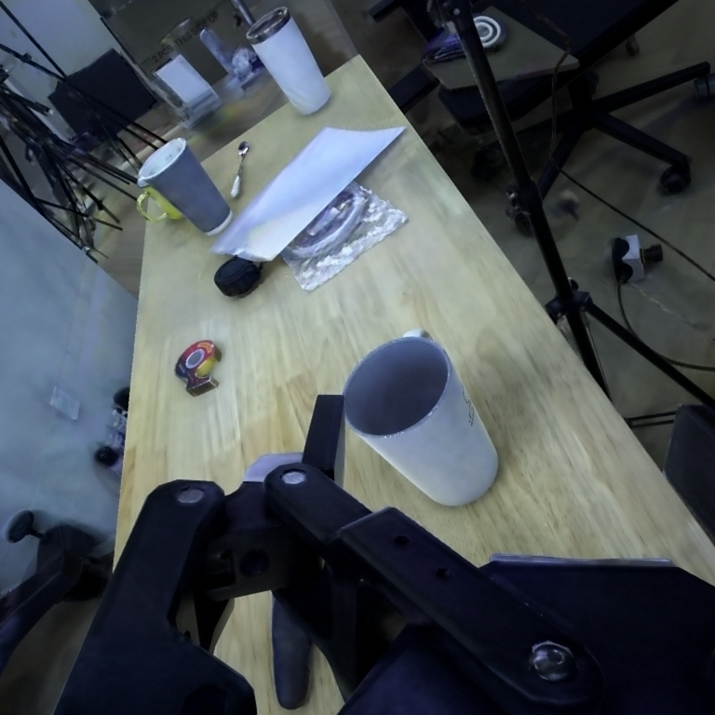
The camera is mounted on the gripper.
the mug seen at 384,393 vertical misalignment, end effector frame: 11.9 centimetres down
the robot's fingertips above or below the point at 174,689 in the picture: above
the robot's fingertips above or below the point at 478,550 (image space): above
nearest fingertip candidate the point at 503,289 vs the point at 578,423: the point at 578,423
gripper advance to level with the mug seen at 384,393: 26.6 centimetres
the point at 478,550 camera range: 44.8 centimetres
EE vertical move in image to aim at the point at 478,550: down
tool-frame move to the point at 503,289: 8.8 centimetres to the right, 7.9 centimetres down, 42.9 centimetres forward
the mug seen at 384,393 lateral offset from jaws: 3.0 centimetres to the left
